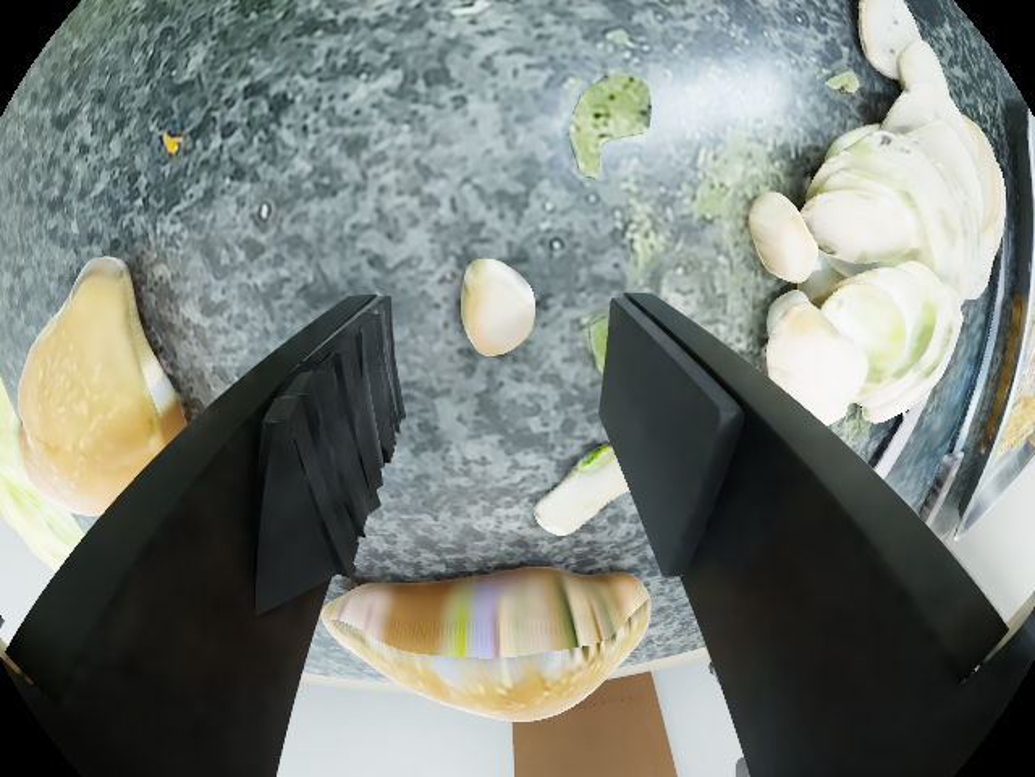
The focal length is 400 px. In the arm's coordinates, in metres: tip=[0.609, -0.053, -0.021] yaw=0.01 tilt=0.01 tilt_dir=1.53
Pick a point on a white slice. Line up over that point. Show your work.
White slice: at (880, 410)
Where the gripper would land: (500, 317)
Error right in the picture ≈ 0.173 m
Error up in the picture ≈ -0.035 m
Picture right, in the arm's axes = (cos(yaw), sin(yaw)) = (cos(0.01), sin(0.01)) = (1.000, 0.010)
Picture up, in the arm's axes = (-sin(yaw), cos(yaw)) = (-0.010, 1.000)
Move = error right × picture right + error up × picture up = 0.173 × (1.000, 0.010) + (-0.035) × (-0.010, 1.000) = (0.173, -0.033) m
Target = tip + move = (0.609, -0.053) + (0.173, -0.033) = (0.782, -0.086) m
Length of the move = √(0.173² + (-0.033)²) = 0.176 m
Lined up before moving (within 0.02 m)? 0.176 ≥ 0.02, so no
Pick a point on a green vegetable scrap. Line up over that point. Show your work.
Green vegetable scrap: at (616, 114)
Where the gripper would land: (500, 317)
Error right in the picture ≈ 0.032 m
Error up in the picture ≈ 0.060 m
Picture right, in the arm's axes = (cos(yaw), sin(yaw)) = (cos(0.01), sin(0.01)) = (1.000, 0.010)
Picture up, in the arm's axes = (-sin(yaw), cos(yaw)) = (-0.010, 1.000)
Move = error right × picture right + error up × picture up = 0.032 × (1.000, 0.010) + 0.060 × (-0.010, 1.000) = (0.031, 0.060) m
Target = tip + move = (0.609, -0.053) + (0.031, 0.060) = (0.640, 0.007) m
Length of the move = √(0.031² + 0.060²) = 0.068 m
Lined up before moving (within 0.02 m)? 0.068 ≥ 0.02, so no
